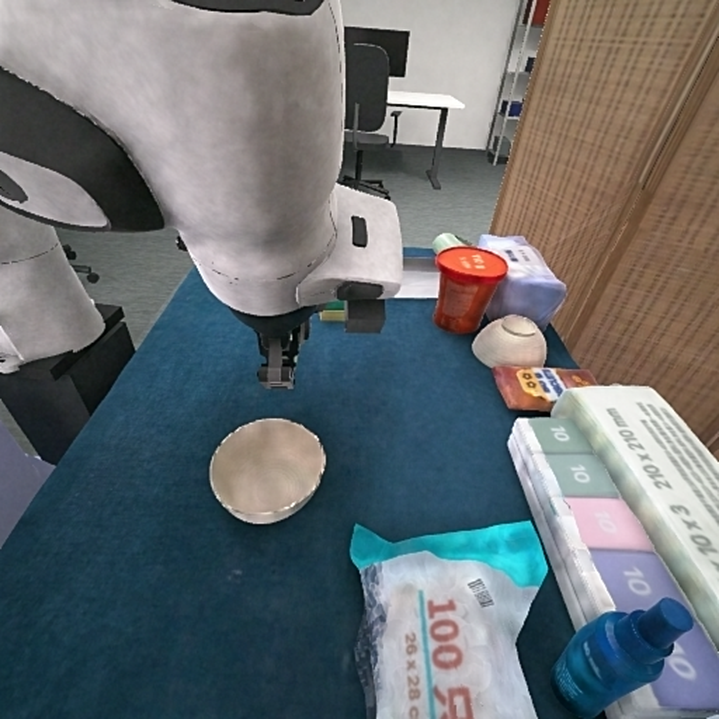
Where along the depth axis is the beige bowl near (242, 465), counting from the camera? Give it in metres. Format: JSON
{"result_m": 0.450}
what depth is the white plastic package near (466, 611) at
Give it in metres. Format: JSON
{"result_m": 0.317}
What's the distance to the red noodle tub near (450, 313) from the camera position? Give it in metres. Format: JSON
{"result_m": 0.692}
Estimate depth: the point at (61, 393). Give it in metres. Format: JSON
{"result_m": 0.601}
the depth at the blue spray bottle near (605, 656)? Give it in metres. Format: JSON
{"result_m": 0.262}
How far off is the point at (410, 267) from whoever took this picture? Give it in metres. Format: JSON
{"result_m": 0.879}
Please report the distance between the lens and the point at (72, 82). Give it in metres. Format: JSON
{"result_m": 0.127}
